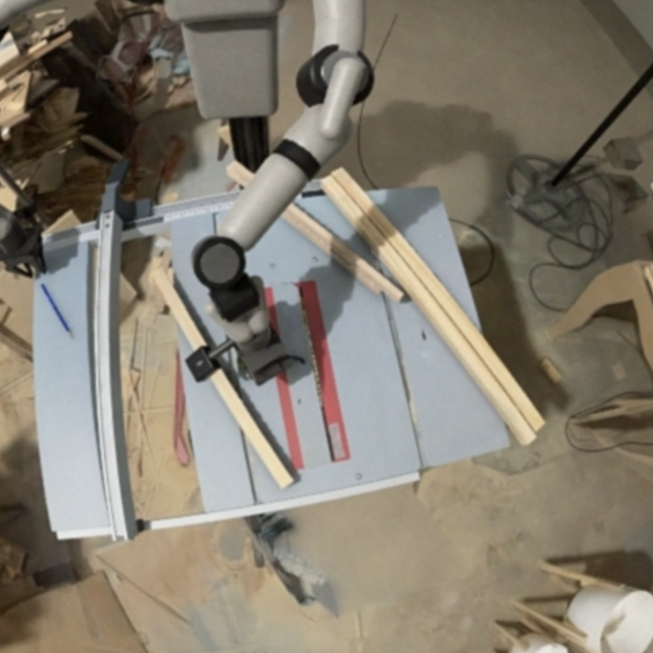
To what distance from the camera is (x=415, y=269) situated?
2.700ft

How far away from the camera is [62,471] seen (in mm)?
693

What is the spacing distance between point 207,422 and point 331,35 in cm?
62.7

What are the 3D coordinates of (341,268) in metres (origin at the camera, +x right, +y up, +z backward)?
(0.028, 0.110, -0.838)

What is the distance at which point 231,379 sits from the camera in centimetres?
76.4

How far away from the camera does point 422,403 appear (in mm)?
770

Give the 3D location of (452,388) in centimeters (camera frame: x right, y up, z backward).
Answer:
(22.9, -11.2, -78.1)

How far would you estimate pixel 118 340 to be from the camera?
758 millimetres

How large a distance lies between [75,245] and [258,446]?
1.874 ft

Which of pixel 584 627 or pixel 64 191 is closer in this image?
pixel 584 627

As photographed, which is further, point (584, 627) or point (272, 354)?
point (584, 627)

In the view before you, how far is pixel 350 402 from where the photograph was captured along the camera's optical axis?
0.764 meters

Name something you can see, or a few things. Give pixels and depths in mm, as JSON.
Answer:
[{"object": "aluminium rip fence", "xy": [108, 323], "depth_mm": 724}, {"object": "measuring rail", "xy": [157, 218], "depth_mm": 856}, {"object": "wooden strip", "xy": [377, 218], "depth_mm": 851}, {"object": "large white pot", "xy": [613, 617], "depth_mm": 1110}, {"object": "blade insert", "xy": [283, 298], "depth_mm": 813}]

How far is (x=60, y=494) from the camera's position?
0.680 m

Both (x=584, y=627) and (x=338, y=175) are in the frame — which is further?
(x=584, y=627)

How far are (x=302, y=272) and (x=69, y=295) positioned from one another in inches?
18.61

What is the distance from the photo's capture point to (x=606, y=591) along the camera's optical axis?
1042mm

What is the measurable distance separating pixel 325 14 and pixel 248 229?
11.99 inches
